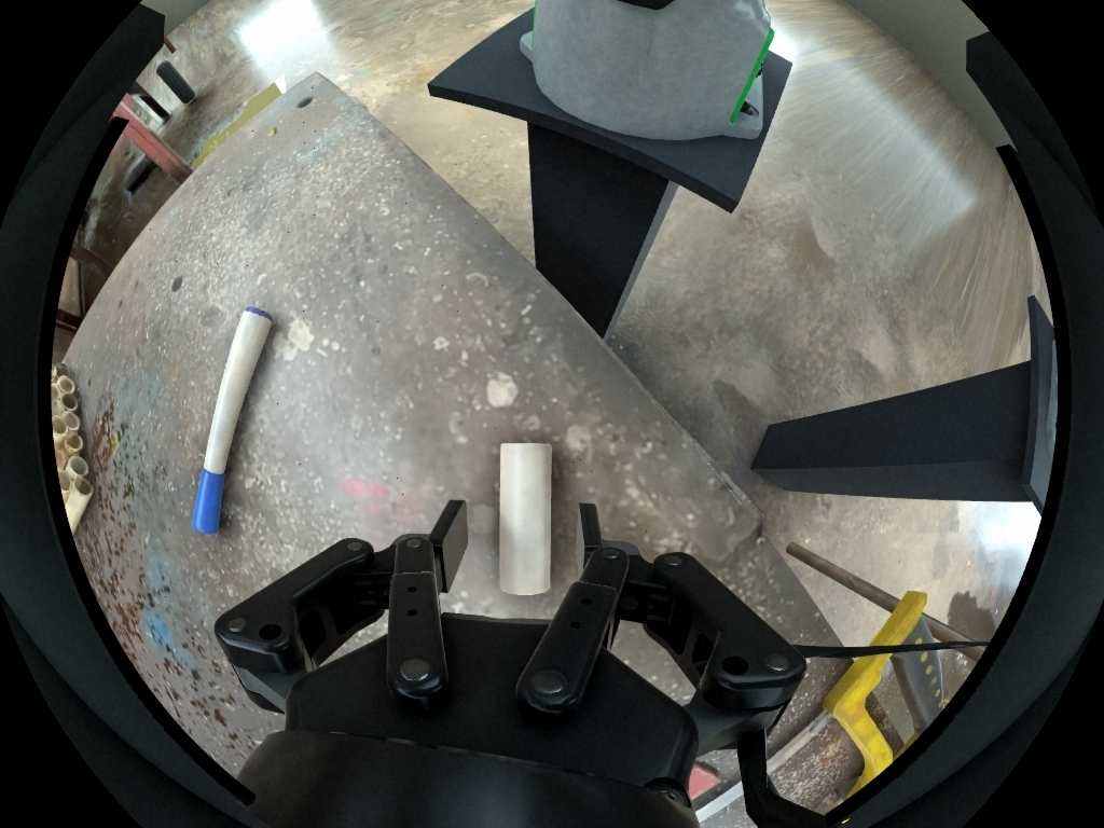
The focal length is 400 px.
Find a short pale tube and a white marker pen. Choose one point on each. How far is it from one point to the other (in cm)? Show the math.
Short pale tube: pixel (529, 466), depth ≈ 16.3 cm
White marker pen: pixel (215, 459), depth ≈ 16.8 cm
Offset across the image ≈ 17.9 cm
Depth offset = 16.8 - 16.3 = 0.5 cm
Straight-line distance = √(offset across the image² + depth offset²) = √(17.9² + 0.5²) = 17.9 cm
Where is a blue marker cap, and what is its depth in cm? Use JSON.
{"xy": [209, 519], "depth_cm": 16.4}
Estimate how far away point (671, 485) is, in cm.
18.4
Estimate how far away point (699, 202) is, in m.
1.050
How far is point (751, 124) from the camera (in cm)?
19.3
